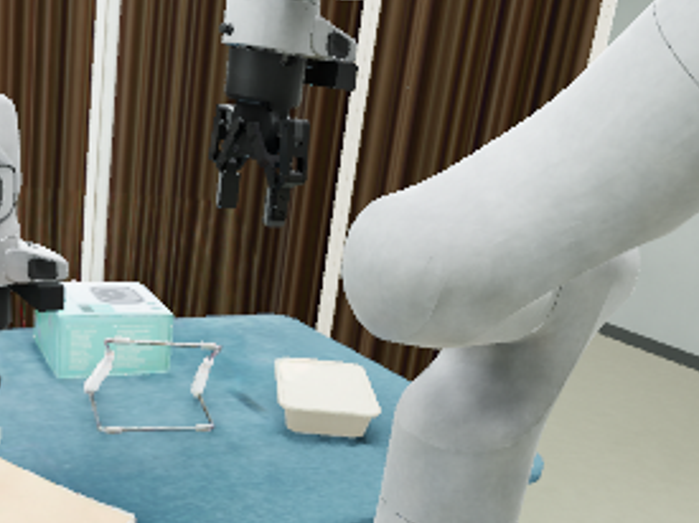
| farther from camera (the beige plastic container @ (308, 420) vs the spot at pixel (552, 242)) | The beige plastic container @ (308, 420) |
| the beige notebook @ (8, 516) to the beige plastic container @ (308, 420) dist | 41.6 cm |
| more distant of the spot at pixel (115, 323) / the beige notebook @ (8, 516) | The spot at pixel (115, 323) |
| the white folding stand @ (202, 427) range from camera | 104.6 cm |
